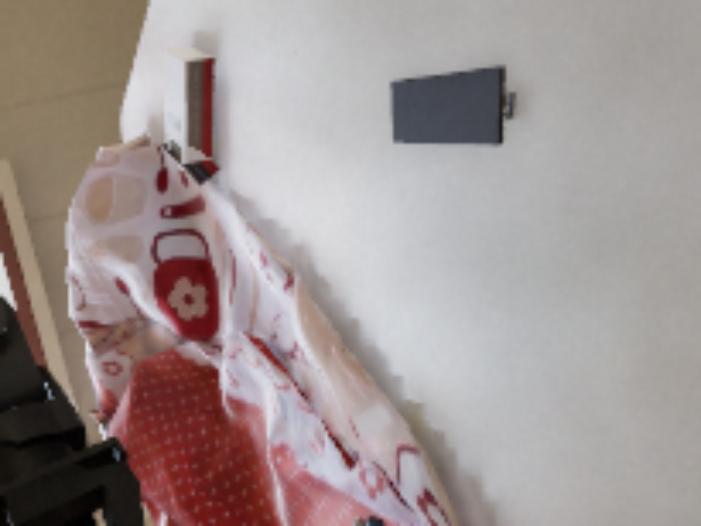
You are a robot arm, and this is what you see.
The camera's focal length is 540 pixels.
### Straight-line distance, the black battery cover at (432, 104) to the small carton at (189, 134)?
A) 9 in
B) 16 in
A) 9 in

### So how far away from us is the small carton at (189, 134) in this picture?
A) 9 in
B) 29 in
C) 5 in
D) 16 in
D) 16 in

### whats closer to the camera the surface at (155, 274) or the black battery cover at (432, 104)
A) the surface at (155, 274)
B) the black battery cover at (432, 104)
B) the black battery cover at (432, 104)

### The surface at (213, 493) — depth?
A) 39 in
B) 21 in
B) 21 in

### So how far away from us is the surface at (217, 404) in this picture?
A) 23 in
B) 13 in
A) 23 in

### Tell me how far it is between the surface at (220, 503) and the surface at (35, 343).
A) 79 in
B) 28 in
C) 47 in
B) 28 in

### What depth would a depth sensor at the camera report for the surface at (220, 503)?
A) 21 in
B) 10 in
A) 21 in

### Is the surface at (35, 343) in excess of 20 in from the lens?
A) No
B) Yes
B) Yes

